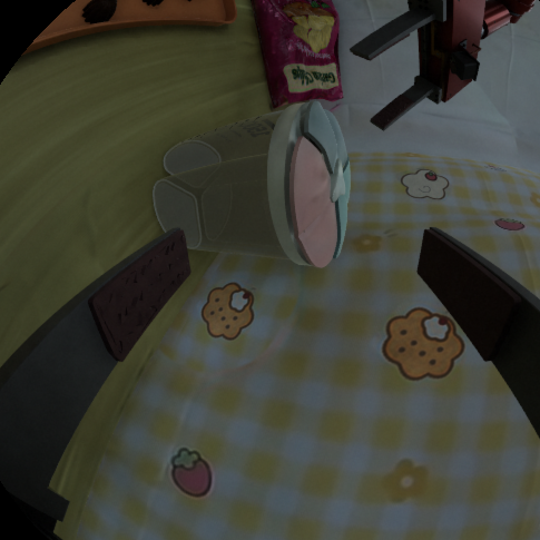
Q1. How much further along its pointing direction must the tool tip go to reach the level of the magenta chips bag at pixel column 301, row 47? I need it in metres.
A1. Approx. 0.362 meters

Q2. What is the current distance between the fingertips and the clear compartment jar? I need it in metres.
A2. Approx. 0.075 meters

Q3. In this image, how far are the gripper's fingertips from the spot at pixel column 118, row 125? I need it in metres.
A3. Approx. 0.198 meters

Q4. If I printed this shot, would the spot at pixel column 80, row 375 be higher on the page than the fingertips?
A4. No

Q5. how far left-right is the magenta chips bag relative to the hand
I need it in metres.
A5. Left 0.007 meters

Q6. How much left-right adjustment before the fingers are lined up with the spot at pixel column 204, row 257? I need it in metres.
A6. Left 0.115 meters

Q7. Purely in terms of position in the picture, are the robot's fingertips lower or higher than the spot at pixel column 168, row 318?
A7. Higher

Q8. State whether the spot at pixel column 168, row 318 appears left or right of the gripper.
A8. Left

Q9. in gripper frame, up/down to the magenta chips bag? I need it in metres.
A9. Up 0.250 meters

